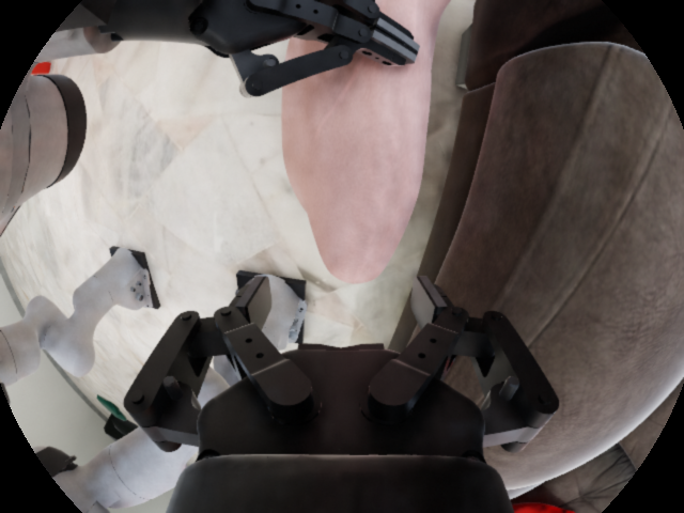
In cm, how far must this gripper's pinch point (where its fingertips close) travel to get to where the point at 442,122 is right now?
41.3

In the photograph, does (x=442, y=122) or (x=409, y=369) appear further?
(x=442, y=122)

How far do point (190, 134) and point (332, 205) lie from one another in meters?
0.46

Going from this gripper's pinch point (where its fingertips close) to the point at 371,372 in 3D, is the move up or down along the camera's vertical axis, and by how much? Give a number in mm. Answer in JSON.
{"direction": "down", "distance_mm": 18}

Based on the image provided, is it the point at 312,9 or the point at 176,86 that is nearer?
the point at 312,9

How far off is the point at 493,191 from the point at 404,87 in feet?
0.34

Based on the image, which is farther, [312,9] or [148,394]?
[312,9]

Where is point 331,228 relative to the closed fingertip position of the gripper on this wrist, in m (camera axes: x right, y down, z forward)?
(-0.007, -0.039, 0.033)

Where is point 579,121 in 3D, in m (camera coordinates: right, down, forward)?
(0.124, -0.071, 0.075)

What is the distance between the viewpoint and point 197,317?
0.10 metres

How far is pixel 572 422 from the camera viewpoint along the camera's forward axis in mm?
94

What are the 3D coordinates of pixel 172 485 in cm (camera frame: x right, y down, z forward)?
(-25.0, 33.8, 19.6)

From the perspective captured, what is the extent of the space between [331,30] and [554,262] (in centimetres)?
17.0

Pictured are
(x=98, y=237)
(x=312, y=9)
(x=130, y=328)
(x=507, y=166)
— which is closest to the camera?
(x=312, y=9)

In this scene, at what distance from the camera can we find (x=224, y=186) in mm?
485

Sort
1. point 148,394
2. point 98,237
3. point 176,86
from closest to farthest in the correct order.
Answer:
point 148,394, point 176,86, point 98,237

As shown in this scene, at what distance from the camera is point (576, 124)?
7.8 cm

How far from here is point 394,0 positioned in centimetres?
11.1

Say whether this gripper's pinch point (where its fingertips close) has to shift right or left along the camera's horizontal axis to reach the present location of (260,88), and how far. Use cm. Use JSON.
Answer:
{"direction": "left", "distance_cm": 3.7}

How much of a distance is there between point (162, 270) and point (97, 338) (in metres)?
1.01

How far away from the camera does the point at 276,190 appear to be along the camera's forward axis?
19.13 inches

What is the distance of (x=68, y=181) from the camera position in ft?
1.55

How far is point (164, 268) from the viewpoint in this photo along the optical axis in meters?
0.60

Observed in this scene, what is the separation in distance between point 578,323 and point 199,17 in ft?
0.80

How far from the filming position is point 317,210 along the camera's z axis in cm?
19.4

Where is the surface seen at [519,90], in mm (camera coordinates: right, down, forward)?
(126, -118, 119)

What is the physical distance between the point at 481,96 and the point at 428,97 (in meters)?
0.16
